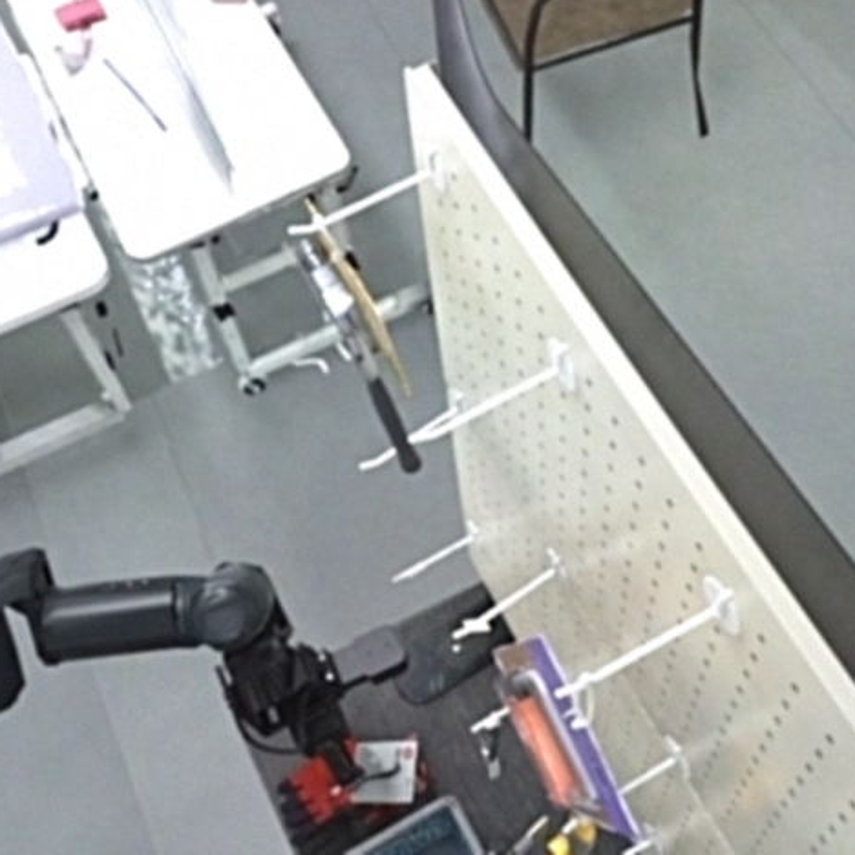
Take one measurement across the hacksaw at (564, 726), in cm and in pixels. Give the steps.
True span ≈ 13.4 cm
Opposite edges: (522, 641), (617, 832)
Span in pixels = √((617 - 522)² + (832 - 641)²) = 213 px
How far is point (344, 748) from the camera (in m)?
1.418
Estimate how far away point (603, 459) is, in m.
0.773
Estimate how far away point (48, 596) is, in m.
1.302
